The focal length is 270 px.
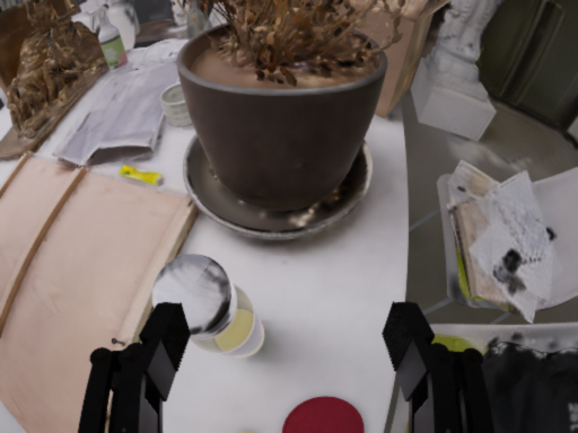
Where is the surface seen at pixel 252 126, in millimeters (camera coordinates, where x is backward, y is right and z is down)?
(-212, -30, -75)

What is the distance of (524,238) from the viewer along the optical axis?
0.592 meters

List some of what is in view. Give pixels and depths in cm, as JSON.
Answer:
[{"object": "dark plant pot", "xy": [288, 123], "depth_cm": 20.7}, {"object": "pale grey paper", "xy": [119, 121], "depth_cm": 42.9}]

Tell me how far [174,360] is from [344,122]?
21.7 cm

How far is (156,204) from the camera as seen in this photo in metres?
0.366

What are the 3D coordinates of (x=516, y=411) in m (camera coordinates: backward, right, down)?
(-0.307, 0.482, 0.413)

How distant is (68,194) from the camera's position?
0.366m

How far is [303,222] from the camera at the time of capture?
354mm

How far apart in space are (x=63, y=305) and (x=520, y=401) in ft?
2.852

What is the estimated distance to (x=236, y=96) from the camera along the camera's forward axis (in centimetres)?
18.9

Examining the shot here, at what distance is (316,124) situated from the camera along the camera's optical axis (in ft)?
0.698

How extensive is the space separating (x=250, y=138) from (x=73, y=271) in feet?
1.088

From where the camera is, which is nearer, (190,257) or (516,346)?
(190,257)

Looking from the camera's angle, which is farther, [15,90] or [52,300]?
[15,90]

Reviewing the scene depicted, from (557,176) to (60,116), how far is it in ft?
5.193

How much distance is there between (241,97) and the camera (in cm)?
18.9

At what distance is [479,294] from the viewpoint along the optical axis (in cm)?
54.6

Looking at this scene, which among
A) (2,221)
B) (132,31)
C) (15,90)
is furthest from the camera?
(132,31)
